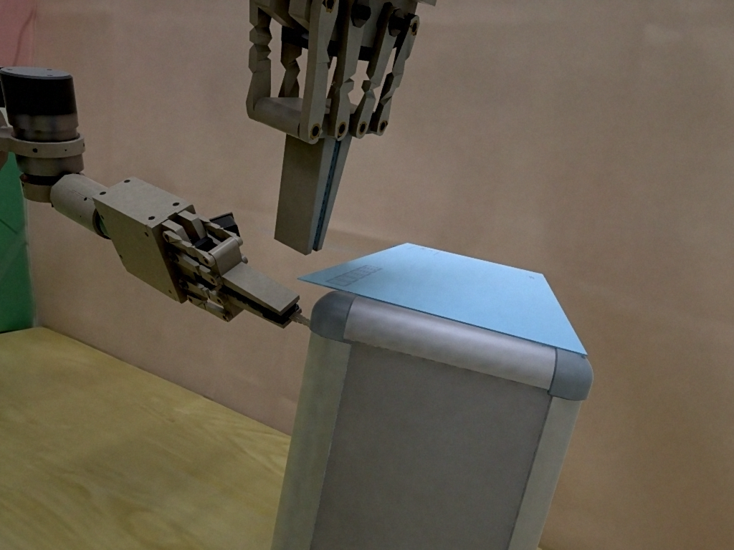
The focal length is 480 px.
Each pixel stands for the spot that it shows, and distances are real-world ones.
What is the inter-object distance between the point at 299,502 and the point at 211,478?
37.7 centimetres

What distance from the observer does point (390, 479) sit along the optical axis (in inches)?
6.84

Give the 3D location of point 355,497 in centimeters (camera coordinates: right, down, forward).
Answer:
(-0.4, 8.2, 17.7)

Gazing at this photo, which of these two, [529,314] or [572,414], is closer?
[572,414]

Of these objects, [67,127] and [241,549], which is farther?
[67,127]

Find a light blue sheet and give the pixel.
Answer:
(373, 278)

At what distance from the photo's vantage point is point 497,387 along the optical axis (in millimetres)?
162

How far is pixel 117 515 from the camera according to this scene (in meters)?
0.43

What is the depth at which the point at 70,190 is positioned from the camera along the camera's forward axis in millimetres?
447

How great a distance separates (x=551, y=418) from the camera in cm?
15.9

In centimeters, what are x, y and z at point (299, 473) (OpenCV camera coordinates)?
(-2.5, 7.4, 18.0)

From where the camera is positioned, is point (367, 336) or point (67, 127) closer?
point (367, 336)

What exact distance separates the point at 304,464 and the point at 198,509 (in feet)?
1.14

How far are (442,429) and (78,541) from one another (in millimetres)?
389

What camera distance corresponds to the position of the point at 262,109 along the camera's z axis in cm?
18.7

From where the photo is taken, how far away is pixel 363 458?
6.87 inches

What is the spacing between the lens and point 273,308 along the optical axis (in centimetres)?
33.7

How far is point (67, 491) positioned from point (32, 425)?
0.13 meters
